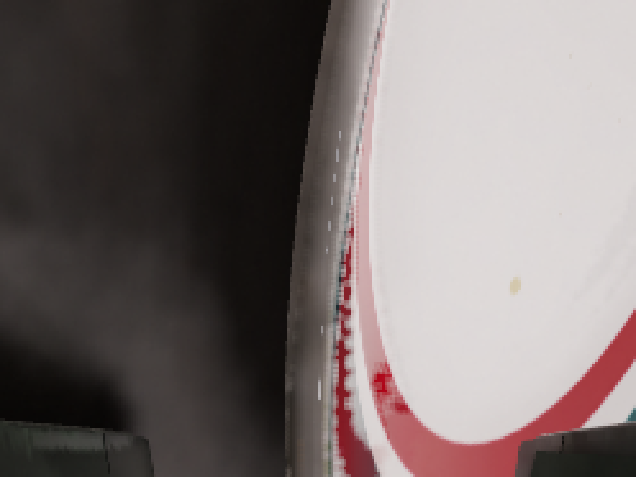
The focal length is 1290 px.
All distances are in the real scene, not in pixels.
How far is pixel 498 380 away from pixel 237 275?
6.3 cm

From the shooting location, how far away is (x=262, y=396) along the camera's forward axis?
0.14m

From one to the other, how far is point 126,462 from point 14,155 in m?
0.03

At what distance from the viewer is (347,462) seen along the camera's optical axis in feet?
0.37

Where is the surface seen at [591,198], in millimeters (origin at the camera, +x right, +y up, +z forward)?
(39, 6, 185)

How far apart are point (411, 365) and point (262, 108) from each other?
0.143 feet

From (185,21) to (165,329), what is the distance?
0.096 feet

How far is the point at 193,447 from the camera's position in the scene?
13.1 cm

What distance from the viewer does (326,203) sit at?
0.08m

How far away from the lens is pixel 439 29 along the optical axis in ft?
0.42

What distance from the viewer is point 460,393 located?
167mm

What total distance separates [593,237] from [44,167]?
0.368ft

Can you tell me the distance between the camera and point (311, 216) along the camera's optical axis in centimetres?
8.5

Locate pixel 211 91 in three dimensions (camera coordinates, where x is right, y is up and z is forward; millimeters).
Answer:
(-9, 13, 113)

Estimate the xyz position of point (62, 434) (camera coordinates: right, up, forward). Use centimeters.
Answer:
(-1.7, -1.3, 8.7)

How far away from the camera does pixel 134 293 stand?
0.372ft

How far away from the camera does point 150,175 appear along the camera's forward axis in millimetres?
110

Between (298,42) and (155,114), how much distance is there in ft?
0.07
